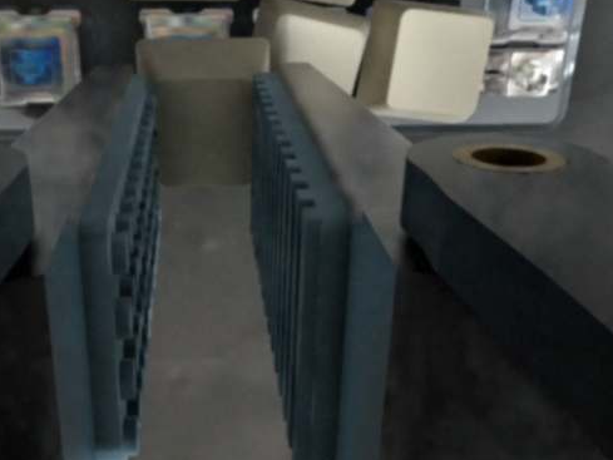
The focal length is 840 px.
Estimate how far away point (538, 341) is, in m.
0.032
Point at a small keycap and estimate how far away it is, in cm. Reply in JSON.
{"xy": [206, 98], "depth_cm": 10.8}
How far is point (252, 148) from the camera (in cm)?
11.1
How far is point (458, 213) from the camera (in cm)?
3.9
